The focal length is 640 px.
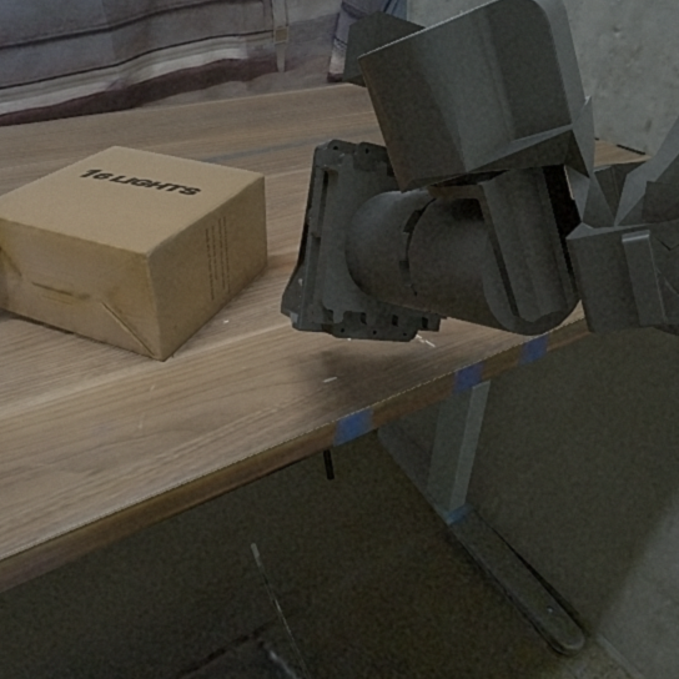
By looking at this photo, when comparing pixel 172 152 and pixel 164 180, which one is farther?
pixel 172 152

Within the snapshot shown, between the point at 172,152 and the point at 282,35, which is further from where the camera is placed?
the point at 282,35

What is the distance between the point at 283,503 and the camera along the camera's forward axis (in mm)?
1450

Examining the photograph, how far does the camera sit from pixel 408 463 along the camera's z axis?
1525mm

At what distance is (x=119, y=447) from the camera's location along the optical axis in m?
0.375

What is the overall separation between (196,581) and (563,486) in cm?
74.0

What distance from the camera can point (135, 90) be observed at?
37.53 inches

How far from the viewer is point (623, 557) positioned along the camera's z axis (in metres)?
1.116

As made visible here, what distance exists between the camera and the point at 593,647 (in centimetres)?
120.1

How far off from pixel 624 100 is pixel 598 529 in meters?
0.724

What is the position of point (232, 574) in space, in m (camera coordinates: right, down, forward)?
(-0.217, 0.478, 1.294)

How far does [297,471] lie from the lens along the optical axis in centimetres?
153.4

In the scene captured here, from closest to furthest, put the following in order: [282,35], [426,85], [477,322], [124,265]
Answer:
[426,85]
[477,322]
[124,265]
[282,35]

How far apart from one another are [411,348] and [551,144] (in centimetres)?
26.9

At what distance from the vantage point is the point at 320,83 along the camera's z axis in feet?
3.693

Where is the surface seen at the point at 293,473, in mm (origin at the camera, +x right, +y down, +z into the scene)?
(-109, 322, 1526)

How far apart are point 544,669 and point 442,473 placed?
15.91 inches
